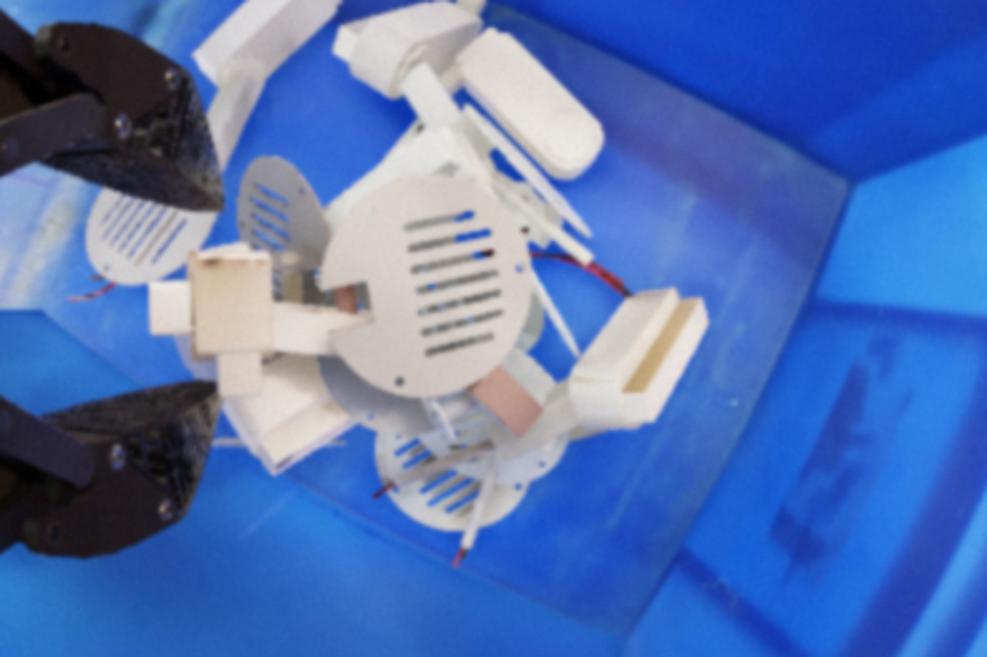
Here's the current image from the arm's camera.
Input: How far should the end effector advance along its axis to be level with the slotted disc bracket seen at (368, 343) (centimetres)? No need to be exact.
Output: around 2 centimetres
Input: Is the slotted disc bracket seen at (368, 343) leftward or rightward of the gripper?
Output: right
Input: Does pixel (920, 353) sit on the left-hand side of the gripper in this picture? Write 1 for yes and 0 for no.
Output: 0
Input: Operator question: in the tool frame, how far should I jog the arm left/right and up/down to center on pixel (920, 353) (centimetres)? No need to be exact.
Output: right: 22 centimetres and down: 2 centimetres
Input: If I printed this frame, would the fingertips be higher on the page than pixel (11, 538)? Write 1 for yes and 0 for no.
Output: 1
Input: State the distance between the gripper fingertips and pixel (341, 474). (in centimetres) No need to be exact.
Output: around 14 centimetres
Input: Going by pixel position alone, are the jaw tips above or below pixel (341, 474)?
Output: above
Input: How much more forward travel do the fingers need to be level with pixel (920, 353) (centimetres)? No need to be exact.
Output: around 1 centimetre
